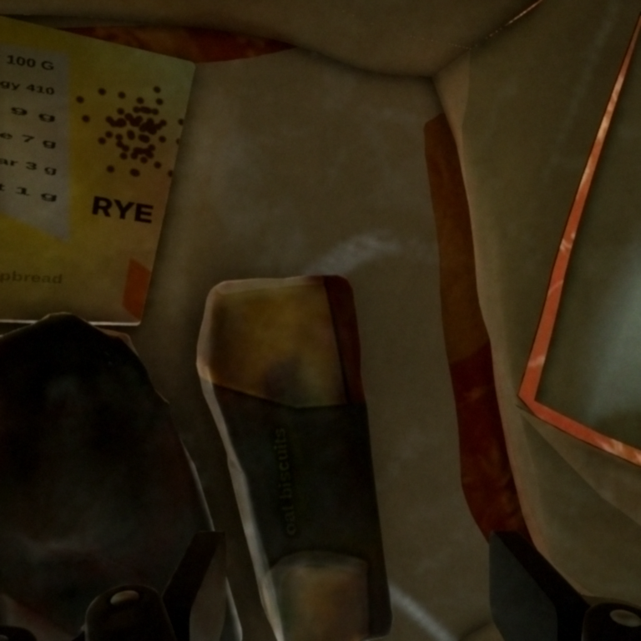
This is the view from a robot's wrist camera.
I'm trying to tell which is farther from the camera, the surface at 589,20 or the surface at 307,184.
the surface at 307,184
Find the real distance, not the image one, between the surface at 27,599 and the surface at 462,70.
about 296 millimeters
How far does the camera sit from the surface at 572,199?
about 154 millimeters
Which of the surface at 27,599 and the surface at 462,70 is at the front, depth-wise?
the surface at 27,599
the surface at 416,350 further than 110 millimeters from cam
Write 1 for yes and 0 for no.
1
